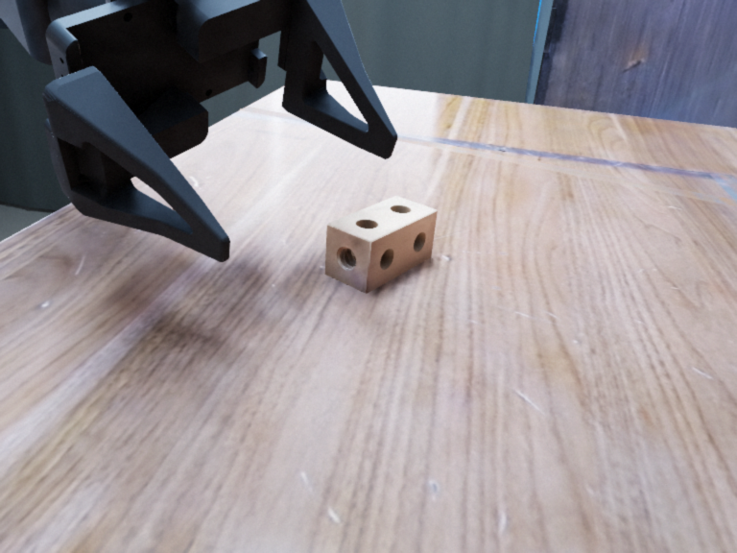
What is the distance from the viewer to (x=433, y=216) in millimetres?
340

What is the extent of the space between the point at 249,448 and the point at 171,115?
15.4cm

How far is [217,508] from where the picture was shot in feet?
0.626

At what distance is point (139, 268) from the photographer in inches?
12.64

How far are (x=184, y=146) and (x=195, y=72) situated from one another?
0.118 feet

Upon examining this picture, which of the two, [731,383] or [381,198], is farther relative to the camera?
[381,198]

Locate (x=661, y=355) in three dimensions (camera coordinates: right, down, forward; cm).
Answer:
(13.6, 3.7, 28.4)

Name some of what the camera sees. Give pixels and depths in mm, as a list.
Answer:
- wooden block (358, 247): 306 mm

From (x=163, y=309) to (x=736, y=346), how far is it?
27.5cm

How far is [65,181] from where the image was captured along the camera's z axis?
246 mm

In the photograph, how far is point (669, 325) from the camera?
30.8 cm

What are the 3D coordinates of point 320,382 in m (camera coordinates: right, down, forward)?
(-0.019, 0.043, 0.249)

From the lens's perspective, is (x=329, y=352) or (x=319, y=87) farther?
(x=319, y=87)

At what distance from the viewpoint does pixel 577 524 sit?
0.640 feet

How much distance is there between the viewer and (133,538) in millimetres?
179

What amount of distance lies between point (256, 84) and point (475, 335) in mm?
172

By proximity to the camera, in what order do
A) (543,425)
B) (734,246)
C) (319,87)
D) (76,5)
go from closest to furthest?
1. (543,425)
2. (76,5)
3. (319,87)
4. (734,246)

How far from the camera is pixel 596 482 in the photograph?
21.1cm
